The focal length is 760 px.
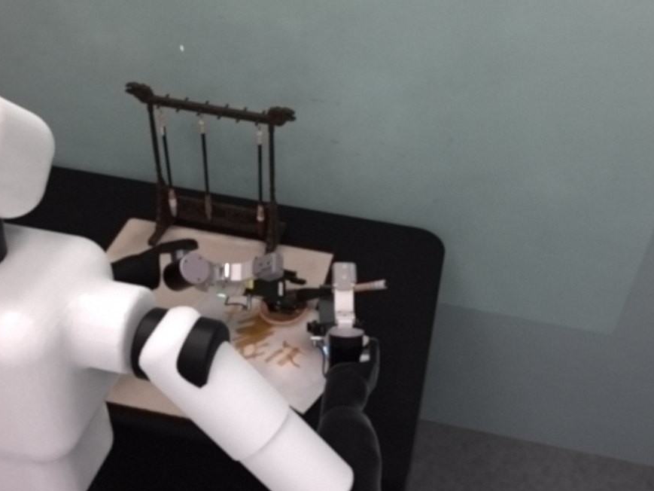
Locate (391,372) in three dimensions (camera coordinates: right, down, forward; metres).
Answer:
(0.125, 0.244, 1.453)

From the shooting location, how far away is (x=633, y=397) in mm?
2013

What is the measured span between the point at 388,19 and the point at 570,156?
1.603 ft

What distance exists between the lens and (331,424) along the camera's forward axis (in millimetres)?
1034

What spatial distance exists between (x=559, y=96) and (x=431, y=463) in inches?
44.81

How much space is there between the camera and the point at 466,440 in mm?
2223

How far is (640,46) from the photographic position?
142.2 centimetres

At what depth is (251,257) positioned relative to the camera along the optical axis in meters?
1.689

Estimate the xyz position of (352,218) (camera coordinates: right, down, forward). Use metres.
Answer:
(0.062, -0.064, 1.814)

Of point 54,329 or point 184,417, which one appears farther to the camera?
point 184,417

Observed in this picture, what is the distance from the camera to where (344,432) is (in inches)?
39.76

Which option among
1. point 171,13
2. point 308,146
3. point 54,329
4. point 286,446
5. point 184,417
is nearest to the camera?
point 54,329

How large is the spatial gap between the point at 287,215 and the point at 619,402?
105.3 centimetres

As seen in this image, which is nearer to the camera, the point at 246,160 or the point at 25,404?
the point at 25,404

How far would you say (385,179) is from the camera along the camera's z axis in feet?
5.772

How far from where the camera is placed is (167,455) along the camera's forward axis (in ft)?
4.555

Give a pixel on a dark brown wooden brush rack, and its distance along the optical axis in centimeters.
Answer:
[274,118], 148.6 centimeters

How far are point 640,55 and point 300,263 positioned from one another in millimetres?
819
